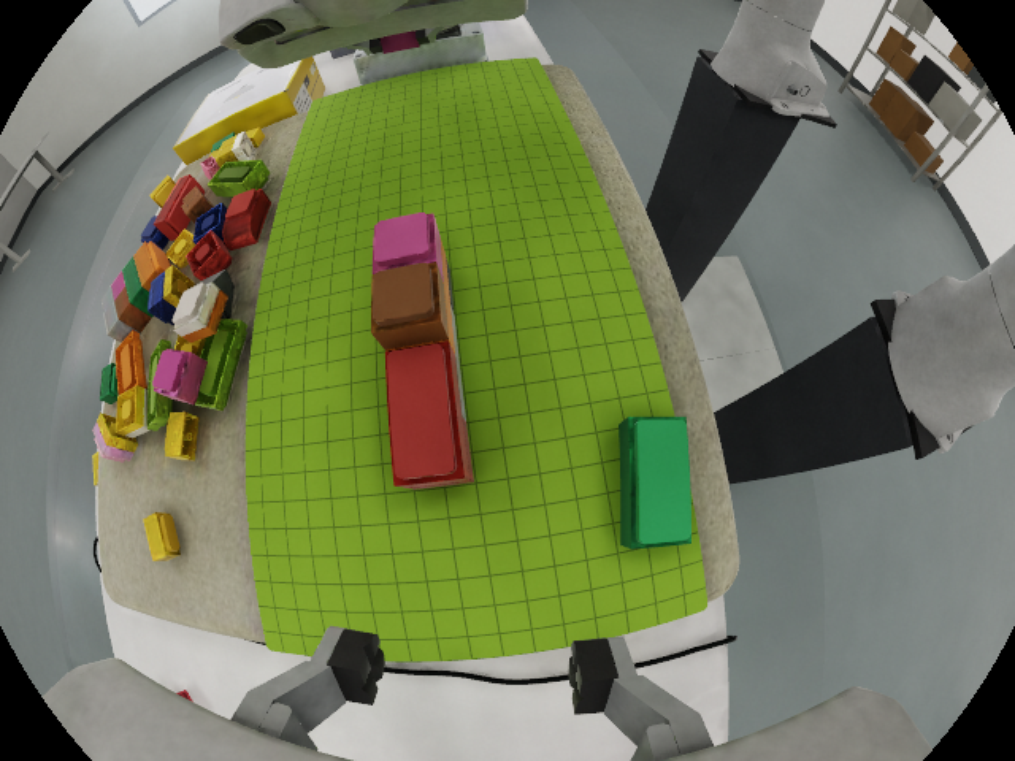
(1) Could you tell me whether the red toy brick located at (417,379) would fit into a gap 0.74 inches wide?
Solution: No
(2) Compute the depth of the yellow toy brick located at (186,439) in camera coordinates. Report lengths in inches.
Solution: About 8.0 inches
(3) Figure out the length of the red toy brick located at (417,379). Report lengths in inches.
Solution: About 2.5 inches
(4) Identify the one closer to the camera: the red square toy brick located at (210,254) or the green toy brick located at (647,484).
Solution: The green toy brick
